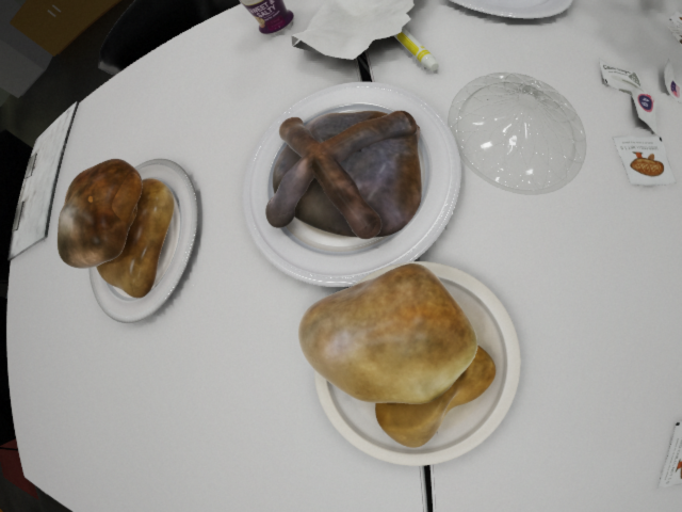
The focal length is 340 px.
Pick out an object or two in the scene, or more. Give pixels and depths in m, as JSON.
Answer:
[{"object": "golden bread roll", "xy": [385, 352], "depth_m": 0.170}, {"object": "clear lid", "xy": [548, 153], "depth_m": 0.217}, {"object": "brown bread", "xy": [379, 155], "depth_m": 0.241}]

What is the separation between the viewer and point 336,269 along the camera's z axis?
25.5 centimetres

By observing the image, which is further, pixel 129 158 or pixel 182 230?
pixel 129 158

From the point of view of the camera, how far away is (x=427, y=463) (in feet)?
0.66

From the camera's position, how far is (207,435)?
0.26 m

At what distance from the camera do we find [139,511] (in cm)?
26.6

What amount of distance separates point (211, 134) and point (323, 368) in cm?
28.3

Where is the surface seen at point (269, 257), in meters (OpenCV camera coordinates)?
(-0.058, 0.001, 0.270)

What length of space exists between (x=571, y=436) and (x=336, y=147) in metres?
0.28

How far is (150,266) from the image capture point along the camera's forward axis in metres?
0.30

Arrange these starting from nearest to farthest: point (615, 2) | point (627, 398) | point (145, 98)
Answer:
point (627, 398), point (615, 2), point (145, 98)

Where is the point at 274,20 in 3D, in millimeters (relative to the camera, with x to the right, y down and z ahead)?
(-80, -283, 334)

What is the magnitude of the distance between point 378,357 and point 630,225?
23.3 cm

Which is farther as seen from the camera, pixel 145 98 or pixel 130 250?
pixel 145 98

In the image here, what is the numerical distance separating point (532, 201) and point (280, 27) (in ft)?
1.13

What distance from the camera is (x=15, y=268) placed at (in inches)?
17.57

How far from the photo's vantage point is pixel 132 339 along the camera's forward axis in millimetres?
311

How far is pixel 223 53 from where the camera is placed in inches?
14.69
